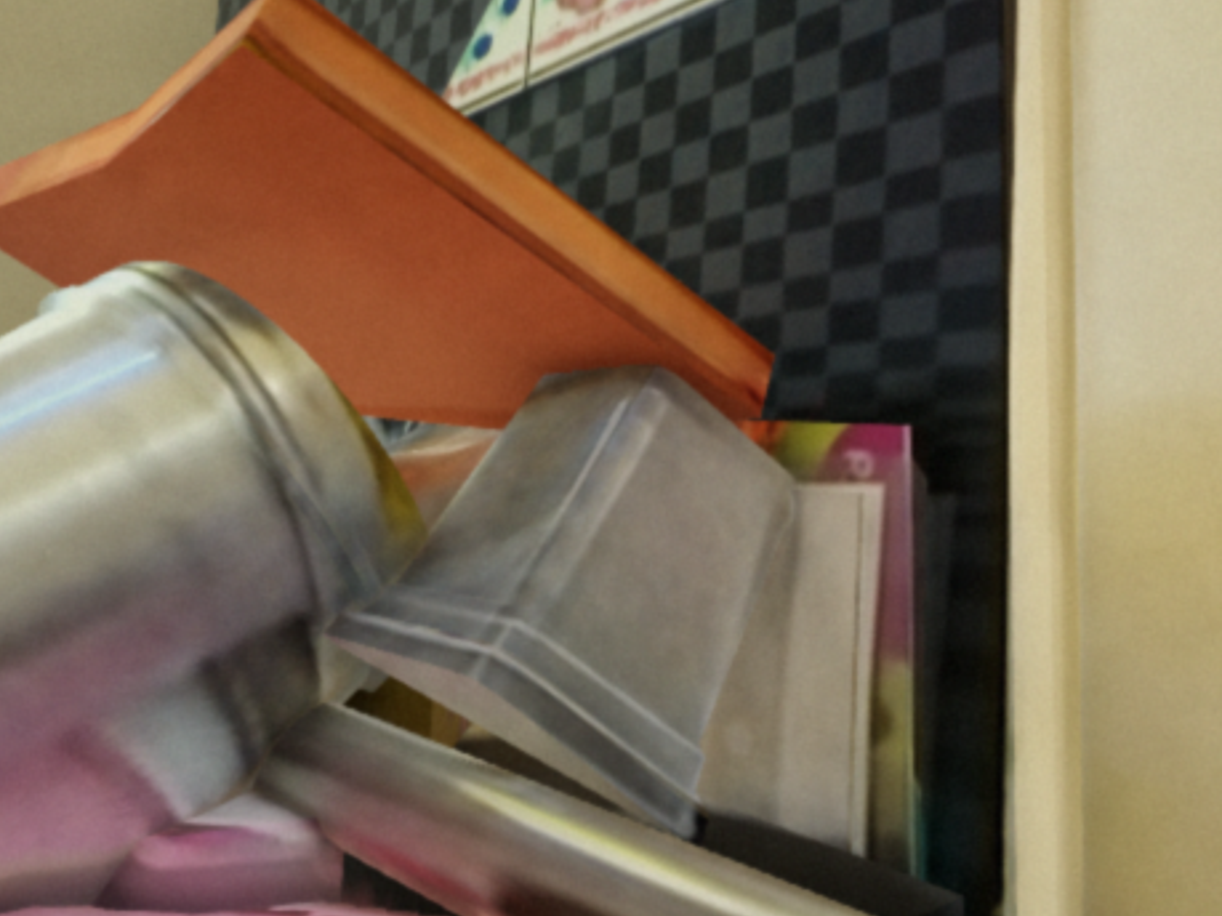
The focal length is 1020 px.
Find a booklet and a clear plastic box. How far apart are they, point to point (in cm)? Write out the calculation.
Booklet: pixel (893, 549), depth ≈ 23.3 cm
Clear plastic box: pixel (592, 595), depth ≈ 20.5 cm
Gap across the image ≈ 6.6 cm
Depth gap = 23.3 − 20.5 = 2.8 cm
Distance = √(gap across the image² + depth gap²) = √(6.6² + 2.8²) = 7.2 cm
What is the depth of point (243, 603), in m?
0.20
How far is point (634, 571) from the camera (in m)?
0.21
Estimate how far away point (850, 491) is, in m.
0.24
